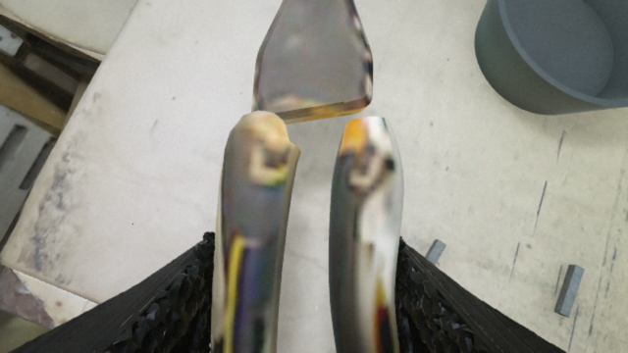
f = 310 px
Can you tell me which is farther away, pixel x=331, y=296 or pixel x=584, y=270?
Pixel x=584, y=270.
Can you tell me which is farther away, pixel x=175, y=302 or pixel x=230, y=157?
Pixel x=230, y=157.
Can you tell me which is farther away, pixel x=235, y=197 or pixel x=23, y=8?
Pixel x=23, y=8.
